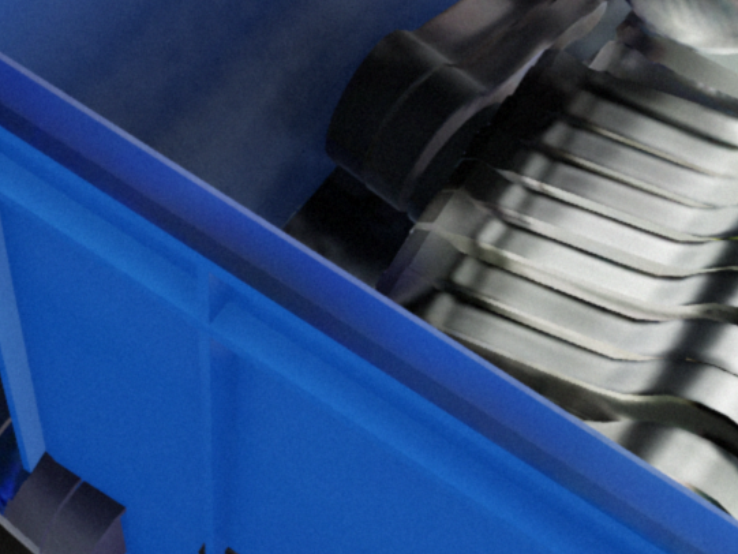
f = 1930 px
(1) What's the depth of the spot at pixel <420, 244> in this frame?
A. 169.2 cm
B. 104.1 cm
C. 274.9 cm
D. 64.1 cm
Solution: D. 64.1 cm
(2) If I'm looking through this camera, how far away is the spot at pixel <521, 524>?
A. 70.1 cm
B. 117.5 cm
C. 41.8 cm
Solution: C. 41.8 cm
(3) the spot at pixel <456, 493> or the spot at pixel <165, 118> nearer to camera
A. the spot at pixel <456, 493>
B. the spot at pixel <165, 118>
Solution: A. the spot at pixel <456, 493>
